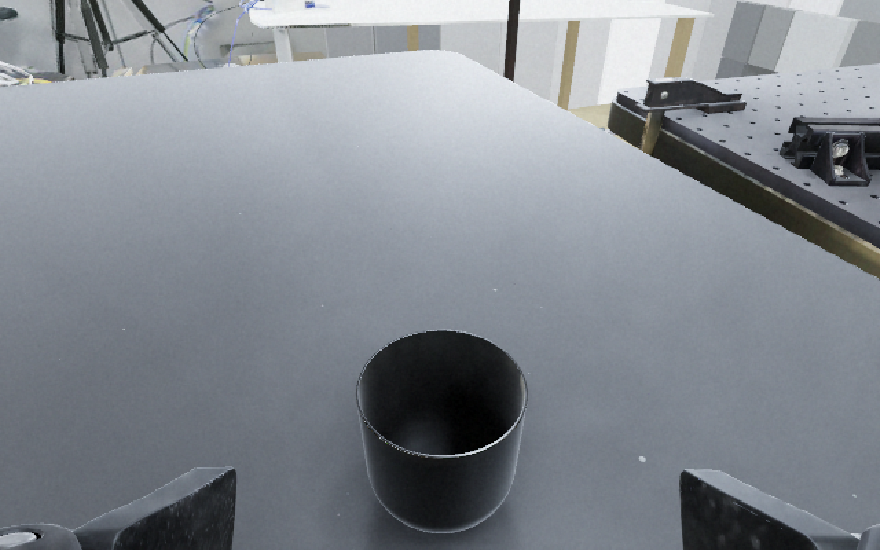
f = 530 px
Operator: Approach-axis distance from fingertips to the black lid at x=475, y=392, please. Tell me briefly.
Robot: The black lid is 9 cm ahead.
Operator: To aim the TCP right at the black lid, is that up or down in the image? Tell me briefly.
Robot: Shift up.
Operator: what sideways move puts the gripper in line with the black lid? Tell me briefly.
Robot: From here, 1 cm to the right.
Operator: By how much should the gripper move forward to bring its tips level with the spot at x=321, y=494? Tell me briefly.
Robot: About 8 cm, forward only.
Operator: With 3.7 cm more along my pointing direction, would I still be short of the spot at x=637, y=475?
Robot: yes
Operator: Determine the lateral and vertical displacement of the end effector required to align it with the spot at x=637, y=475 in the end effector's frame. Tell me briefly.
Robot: It's 7 cm to the right and 2 cm down.
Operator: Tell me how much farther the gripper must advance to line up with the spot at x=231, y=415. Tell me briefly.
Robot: 11 cm in the pointing direction.
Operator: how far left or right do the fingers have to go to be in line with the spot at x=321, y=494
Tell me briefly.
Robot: My estimate is 5 cm to the left.
